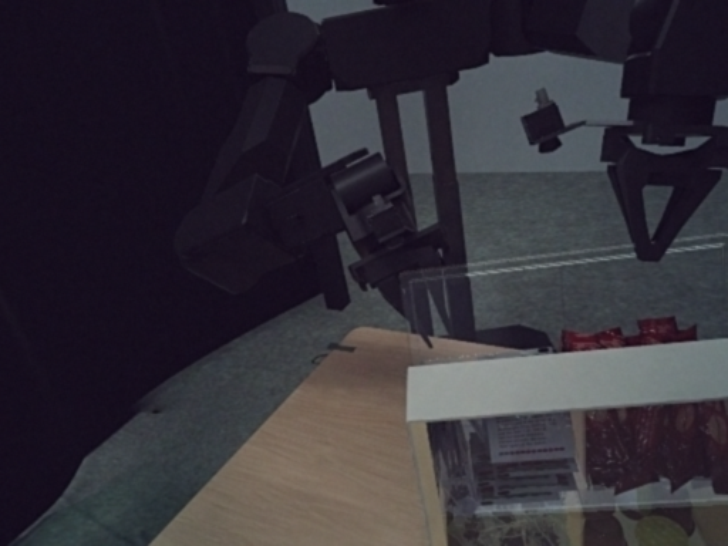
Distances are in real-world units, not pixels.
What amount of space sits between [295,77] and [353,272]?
0.467m

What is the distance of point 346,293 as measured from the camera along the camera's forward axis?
7.988 ft

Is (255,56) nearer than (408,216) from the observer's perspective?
No

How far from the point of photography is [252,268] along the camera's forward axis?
2.503 feet

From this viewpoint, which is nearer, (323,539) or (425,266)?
(425,266)

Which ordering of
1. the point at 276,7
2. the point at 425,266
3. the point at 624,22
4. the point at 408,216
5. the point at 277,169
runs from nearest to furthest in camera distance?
the point at 425,266
the point at 408,216
the point at 624,22
the point at 277,169
the point at 276,7

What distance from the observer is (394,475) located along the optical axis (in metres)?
0.711

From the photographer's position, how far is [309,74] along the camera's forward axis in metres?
0.924

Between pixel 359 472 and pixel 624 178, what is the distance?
0.493 m

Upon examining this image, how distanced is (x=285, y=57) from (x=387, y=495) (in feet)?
2.162

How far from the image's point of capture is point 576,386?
43.0cm

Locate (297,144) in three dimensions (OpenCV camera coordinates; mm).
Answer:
(-247, -481, 2110)

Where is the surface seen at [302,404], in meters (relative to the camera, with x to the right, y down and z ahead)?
(-0.095, 0.203, 0.872)

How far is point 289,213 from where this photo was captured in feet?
2.267

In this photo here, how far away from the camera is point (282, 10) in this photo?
1.932 m

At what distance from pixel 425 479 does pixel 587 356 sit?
0.166 metres

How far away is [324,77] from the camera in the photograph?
955mm

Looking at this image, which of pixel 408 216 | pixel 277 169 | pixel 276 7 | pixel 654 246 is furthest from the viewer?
pixel 276 7

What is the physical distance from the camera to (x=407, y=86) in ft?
3.451

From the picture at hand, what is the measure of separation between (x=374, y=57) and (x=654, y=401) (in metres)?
0.696

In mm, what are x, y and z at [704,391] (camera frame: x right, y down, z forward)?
(242, 84, 402)

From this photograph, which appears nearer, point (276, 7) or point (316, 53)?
point (316, 53)

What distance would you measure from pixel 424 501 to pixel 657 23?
15.79 inches
